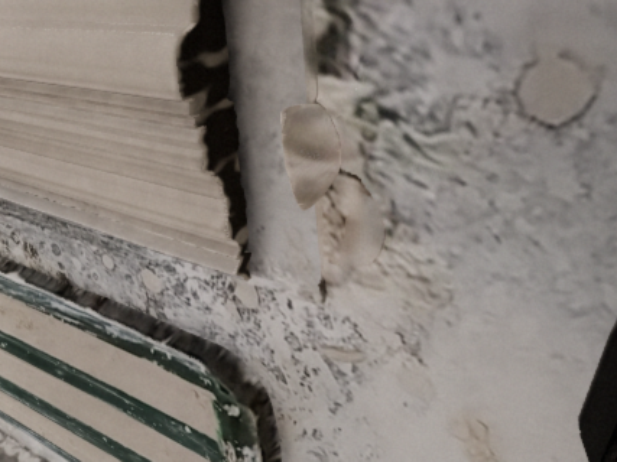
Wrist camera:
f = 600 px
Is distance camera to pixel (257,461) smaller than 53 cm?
yes

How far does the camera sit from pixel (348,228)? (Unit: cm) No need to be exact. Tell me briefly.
Along the camera's viewing axis, pixel (348,228) is 29 cm out.

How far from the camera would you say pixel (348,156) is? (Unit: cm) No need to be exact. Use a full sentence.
The estimated depth of pixel (348,156) from the camera is 27 cm.

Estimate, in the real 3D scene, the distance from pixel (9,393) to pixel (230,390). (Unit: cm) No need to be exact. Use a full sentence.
The real-world distance between pixel (9,393) and pixel (230,390) is approximately 34 cm.

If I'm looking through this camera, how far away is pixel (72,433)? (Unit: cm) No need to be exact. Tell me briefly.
By my estimate, pixel (72,433) is 55 cm from the camera.

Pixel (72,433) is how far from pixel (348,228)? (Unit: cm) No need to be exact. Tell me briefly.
The Euclidean distance from pixel (348,228) to pixel (72,433) measures 40 cm.

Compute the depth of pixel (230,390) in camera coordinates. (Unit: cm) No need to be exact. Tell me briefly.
The distance between the lens and pixel (230,390) is 37 cm.

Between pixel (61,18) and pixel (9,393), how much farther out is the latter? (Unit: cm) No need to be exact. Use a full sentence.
The difference in camera distance, pixel (9,393) minus pixel (61,18), is 29 cm.

